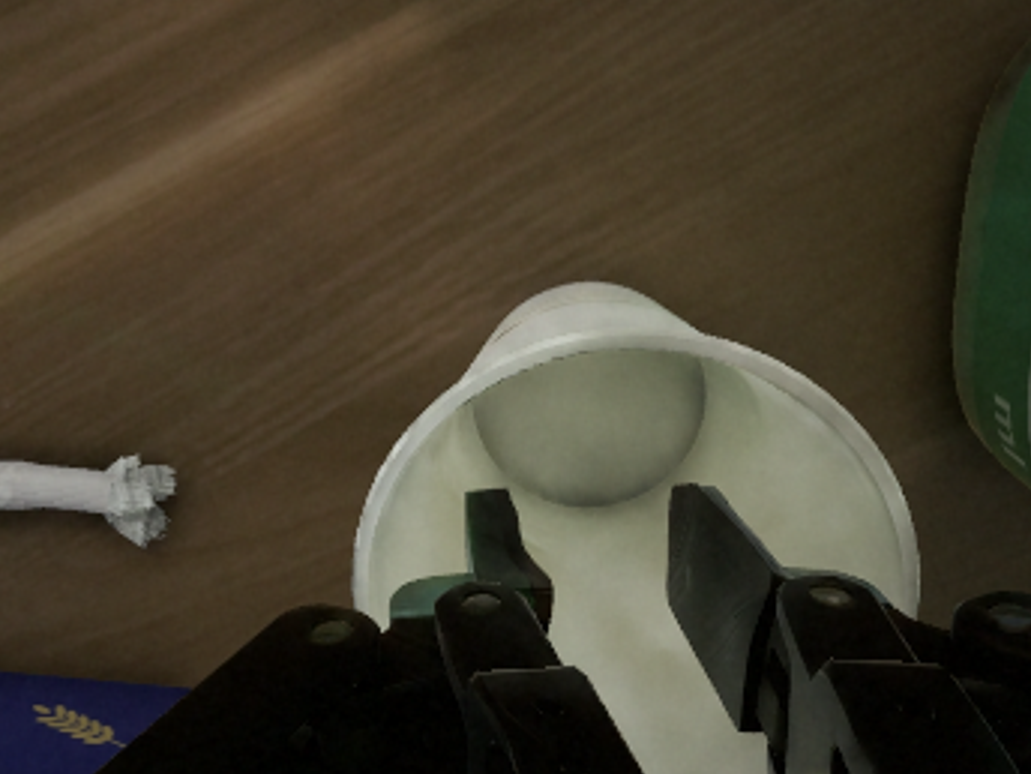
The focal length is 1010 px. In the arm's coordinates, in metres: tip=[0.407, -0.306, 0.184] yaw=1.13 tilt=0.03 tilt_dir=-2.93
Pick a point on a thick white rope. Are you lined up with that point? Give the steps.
Thick white rope: at (136, 514)
Where the gripper would land: (526, 391)
Offset right in the picture ≈ -0.105 m
Offset up in the picture ≈ -0.032 m
Picture right, in the arm's axes = (cos(yaw), sin(yaw)) = (cos(1.13), sin(1.13)) = (0.427, 0.904)
Picture up, in the arm's axes = (-sin(yaw), cos(yaw)) = (-0.904, 0.427)
Move = offset right · picture right + offset up · picture up = -0.105 · (0.427, 0.904) + (-0.032) · (-0.904, 0.427) = (-0.016, -0.109) m
Target = tip + move = (0.407, -0.306) + (-0.016, -0.109) = (0.391, -0.415) m
Distance to move = √((-0.016)² + (-0.109)²) = 0.110 m
Lined up (within 0.02 m)? 0.110 ≥ 0.02, so no
